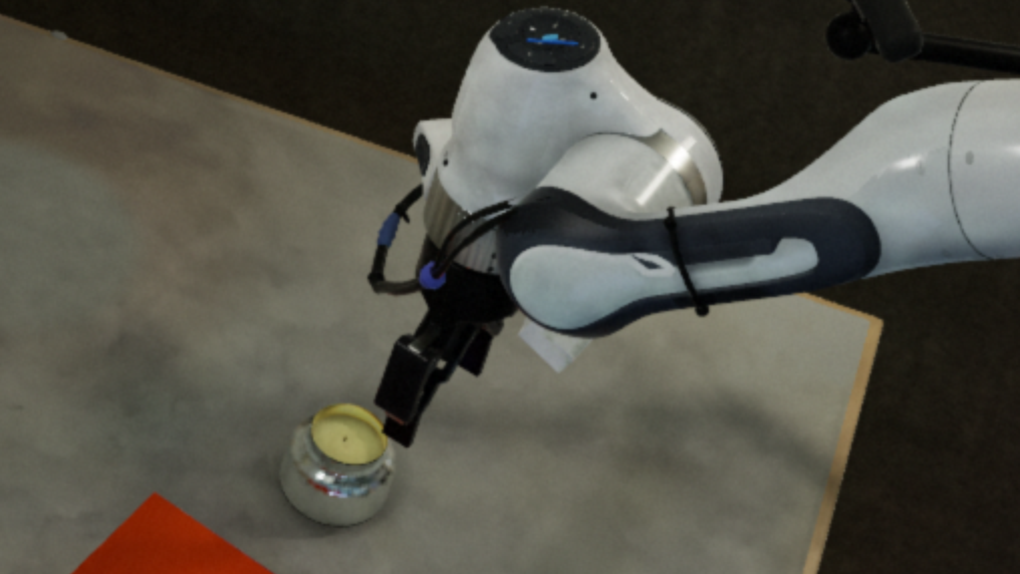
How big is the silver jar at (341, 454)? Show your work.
True size ≈ 9.1 cm
Edges: (319, 523), (358, 405)
Apparent size = √((358 − 319)² + (523 − 405)²) = 124 px
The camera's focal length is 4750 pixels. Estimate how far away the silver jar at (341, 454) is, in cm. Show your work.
Depth = focal length × true size / apparent size = 4750 × 9.1 / 124 = 348.6 cm
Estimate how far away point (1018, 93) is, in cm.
287.8
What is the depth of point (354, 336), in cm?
361.2
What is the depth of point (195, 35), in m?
4.85
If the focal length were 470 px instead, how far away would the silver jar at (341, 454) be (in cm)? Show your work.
Depth = focal length × true size / apparent size = 470 × 9.1 / 124 = 34.5 cm
